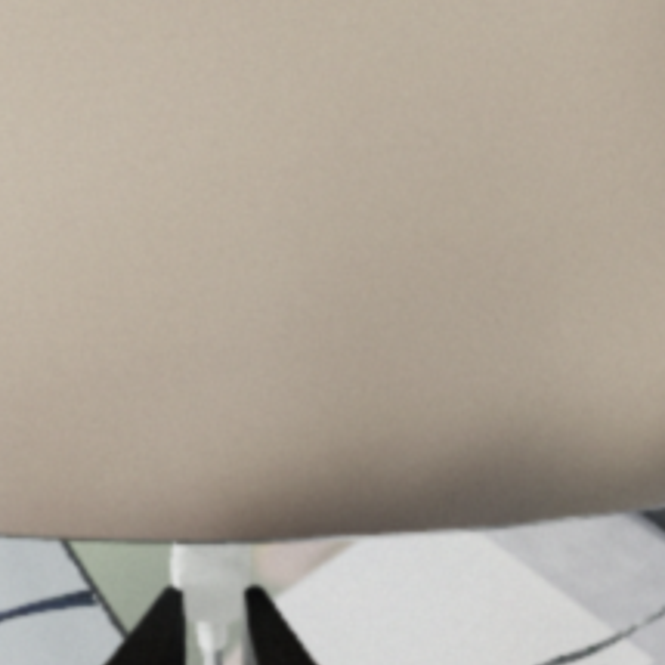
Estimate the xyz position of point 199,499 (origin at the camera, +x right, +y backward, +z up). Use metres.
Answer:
(-0.017, -0.087, -0.022)

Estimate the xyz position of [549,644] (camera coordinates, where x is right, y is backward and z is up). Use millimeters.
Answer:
(122, -323, -164)

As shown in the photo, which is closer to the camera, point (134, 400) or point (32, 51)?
point (32, 51)

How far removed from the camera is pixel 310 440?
0.08m

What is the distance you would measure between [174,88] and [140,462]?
0.05 meters

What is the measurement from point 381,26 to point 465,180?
18 mm

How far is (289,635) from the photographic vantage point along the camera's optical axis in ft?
0.28

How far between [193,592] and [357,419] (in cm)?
4.4

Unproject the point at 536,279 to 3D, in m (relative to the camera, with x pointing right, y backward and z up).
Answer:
(0.024, -0.076, 0.006)

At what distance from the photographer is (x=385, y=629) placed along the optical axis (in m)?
0.34

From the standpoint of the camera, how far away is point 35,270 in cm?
6.4

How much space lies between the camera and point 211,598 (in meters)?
0.10

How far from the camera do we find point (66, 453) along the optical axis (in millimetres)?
78

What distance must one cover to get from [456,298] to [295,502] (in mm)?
36

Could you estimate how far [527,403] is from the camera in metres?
0.09

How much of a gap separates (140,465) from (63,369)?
17 mm

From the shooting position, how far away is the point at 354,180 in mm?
65

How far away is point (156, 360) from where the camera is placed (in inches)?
2.87
